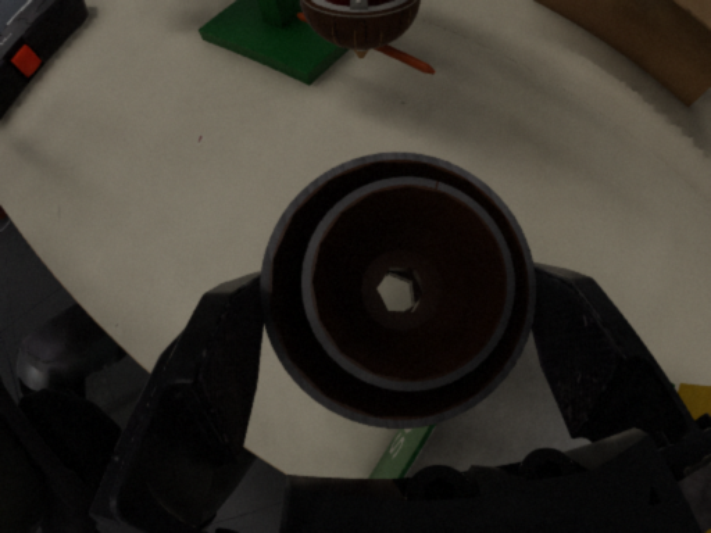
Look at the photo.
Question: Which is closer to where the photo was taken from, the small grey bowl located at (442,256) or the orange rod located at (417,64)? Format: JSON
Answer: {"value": "small grey bowl"}

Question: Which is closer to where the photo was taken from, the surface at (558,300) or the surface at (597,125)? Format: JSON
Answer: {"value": "surface at (558,300)"}

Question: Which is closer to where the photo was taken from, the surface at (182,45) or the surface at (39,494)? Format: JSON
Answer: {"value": "surface at (39,494)"}

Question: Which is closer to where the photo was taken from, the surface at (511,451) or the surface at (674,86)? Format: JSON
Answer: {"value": "surface at (511,451)"}

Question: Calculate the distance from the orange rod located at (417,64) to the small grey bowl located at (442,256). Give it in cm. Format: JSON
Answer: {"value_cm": 14.3}

